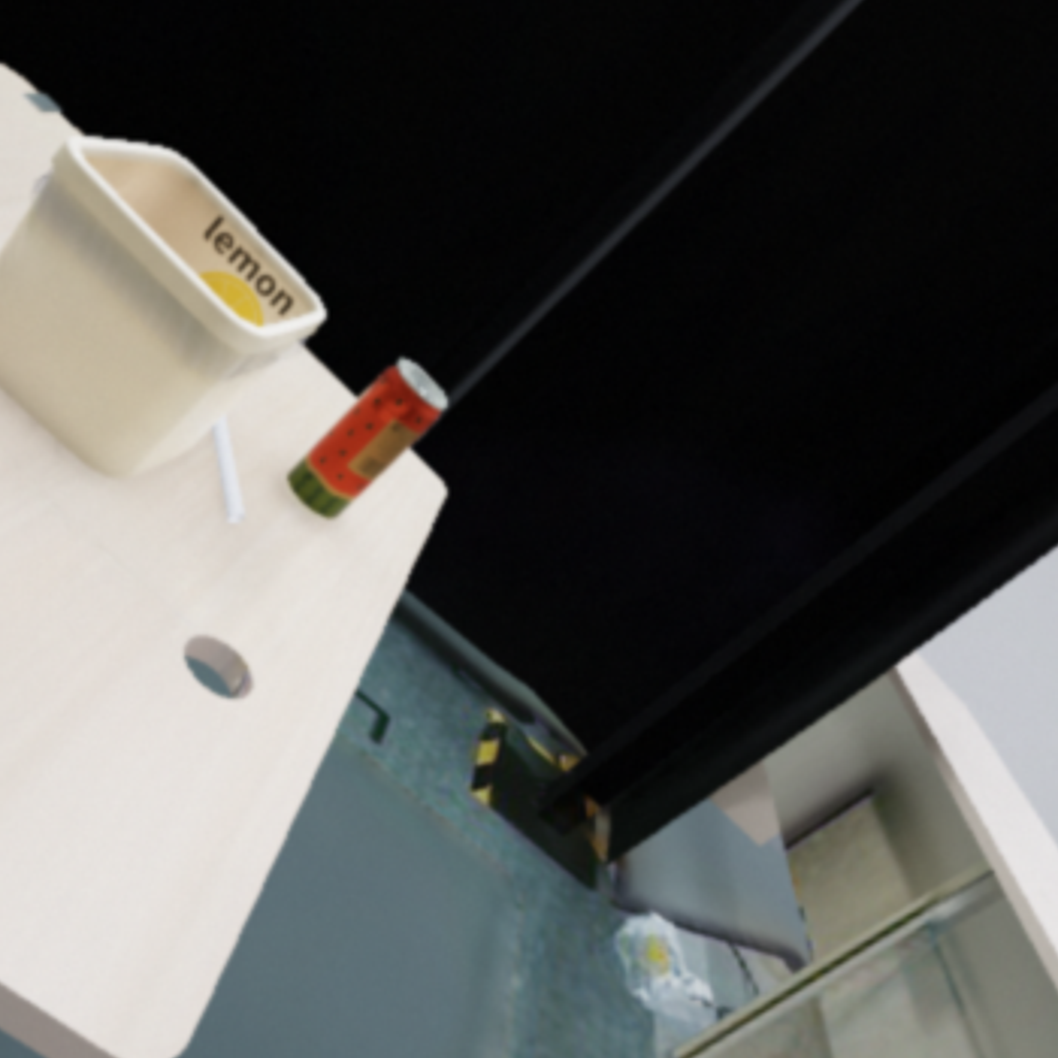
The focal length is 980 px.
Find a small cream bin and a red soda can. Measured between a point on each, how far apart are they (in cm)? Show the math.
Small cream bin: at (137, 285), depth ≈ 58.9 cm
Red soda can: at (327, 491), depth ≈ 81.1 cm
Difference in the image plane ≈ 11.7 cm
Depth difference = 81.1 - 58.9 = 22.2 cm
Total distance = √(difference in the image plane² + depth difference²) = √(11.7² + 22.2²) = 25.1 cm
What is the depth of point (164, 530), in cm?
65.8
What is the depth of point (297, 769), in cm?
60.1
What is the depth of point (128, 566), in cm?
60.5
